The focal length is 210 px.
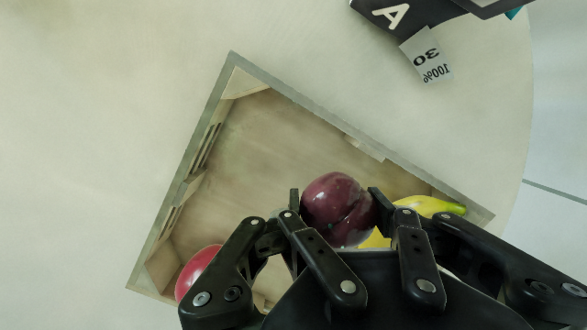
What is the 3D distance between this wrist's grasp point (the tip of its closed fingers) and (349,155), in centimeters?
8.8

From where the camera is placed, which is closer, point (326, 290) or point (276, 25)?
point (326, 290)

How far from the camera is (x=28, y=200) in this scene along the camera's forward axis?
0.850ft

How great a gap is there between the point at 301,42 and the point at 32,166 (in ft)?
1.125

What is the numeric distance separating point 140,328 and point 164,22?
436mm

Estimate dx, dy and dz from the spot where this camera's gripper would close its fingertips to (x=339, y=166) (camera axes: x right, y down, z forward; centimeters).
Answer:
(2.3, -2.6, 7.6)

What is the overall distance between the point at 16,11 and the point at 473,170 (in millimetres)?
516

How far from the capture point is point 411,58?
20.1cm

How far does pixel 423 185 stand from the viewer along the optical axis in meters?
0.256

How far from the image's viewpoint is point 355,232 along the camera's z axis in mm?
130

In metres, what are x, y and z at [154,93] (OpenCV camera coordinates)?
(-0.150, -0.077, 0.223)

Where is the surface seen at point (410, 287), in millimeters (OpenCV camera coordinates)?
(39, 40, 69)

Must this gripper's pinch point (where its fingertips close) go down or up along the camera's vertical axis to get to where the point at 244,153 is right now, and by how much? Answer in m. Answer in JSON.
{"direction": "up", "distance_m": 0.041}

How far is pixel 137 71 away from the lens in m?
0.217

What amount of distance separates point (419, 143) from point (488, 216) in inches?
3.93

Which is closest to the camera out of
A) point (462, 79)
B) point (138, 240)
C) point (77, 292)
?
point (462, 79)

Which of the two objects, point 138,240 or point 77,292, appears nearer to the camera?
point 138,240

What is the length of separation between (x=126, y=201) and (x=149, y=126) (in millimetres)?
106

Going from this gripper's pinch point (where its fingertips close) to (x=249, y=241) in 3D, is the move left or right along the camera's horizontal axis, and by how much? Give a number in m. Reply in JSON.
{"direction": "left", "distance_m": 0.054}

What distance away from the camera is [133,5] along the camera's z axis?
0.653ft

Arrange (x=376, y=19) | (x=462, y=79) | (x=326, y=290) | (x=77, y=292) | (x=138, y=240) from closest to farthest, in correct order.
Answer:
(x=326, y=290) → (x=376, y=19) → (x=462, y=79) → (x=138, y=240) → (x=77, y=292)

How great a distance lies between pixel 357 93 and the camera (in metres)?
0.227

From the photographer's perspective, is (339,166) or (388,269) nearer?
(388,269)

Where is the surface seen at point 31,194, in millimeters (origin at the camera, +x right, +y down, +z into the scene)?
(-324, 37, 257)

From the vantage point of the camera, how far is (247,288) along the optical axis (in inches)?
2.93

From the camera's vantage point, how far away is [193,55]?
8.38 inches

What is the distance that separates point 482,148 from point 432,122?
75 mm
